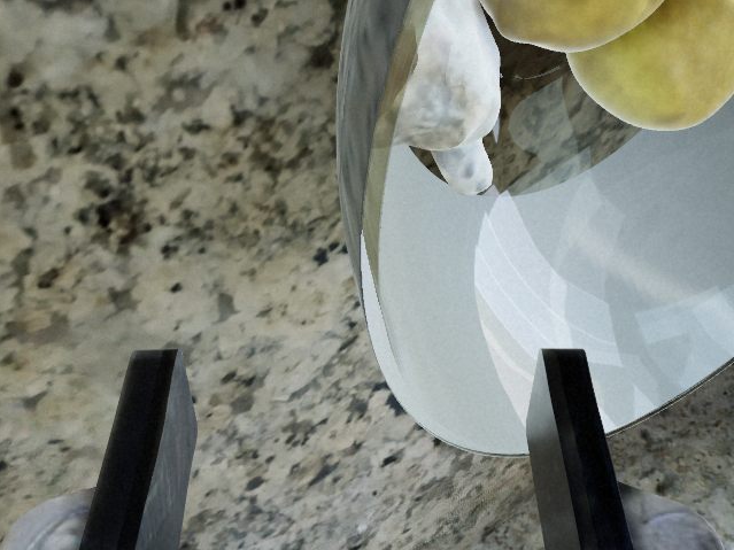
- Tell me how far into the scene point (270, 76) sits, measured from the camera.
A. 26.0cm B. 51.5cm
- A.
- Tell me how far into the scene point (617, 469) sits, measured from the camera.
A. 171.3cm B. 33.0cm C. 98.9cm D. 57.1cm
- D.
- Tell me how far into the scene point (337, 472) sits, measured from the camera.
A. 211.2cm B. 71.0cm C. 41.1cm D. 122.4cm
- C.
- Tell me how far into the scene point (175, 504) sits, measured from the camera.
A. 34.7cm B. 8.0cm C. 21.2cm D. 13.0cm
- D.
- Tell me how far into the scene point (527, 40) sits, measured from the camera.
A. 13.1cm B. 84.1cm C. 24.4cm D. 45.3cm
- C.
- Tell me how far into the scene point (716, 466) sits, measured from the camera.
A. 90.5cm B. 55.7cm
- B.
